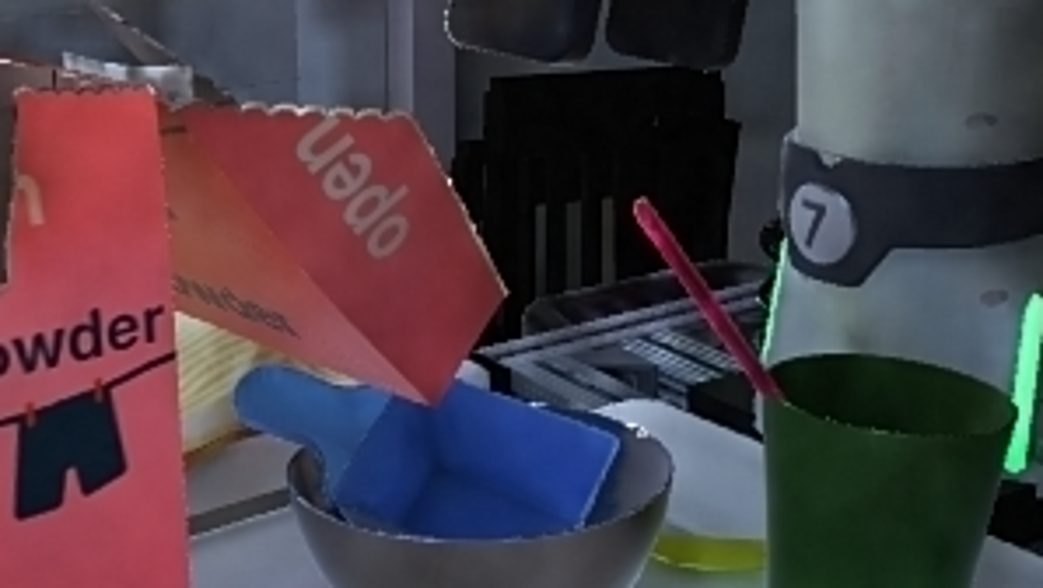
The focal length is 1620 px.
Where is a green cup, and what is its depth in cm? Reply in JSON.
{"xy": [894, 428], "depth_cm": 53.9}
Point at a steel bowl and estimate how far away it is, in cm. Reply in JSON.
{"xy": [617, 540], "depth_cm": 47.0}
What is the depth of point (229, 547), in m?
0.60
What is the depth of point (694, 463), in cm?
65.5
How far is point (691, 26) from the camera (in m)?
0.26
